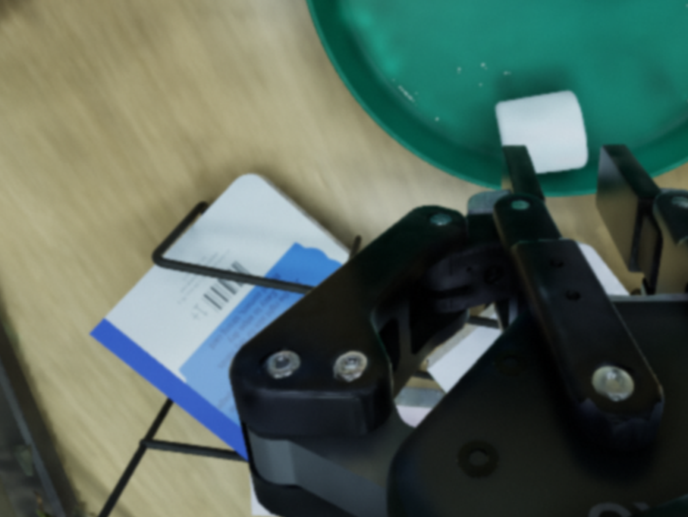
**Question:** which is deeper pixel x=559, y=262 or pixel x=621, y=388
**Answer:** I'd go with pixel x=559, y=262.

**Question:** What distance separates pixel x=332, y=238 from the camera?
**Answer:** 24.2 centimeters, roughly.

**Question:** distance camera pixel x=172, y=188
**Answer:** The depth is 26.0 centimeters.

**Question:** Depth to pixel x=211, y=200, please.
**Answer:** That's 26.0 centimeters.

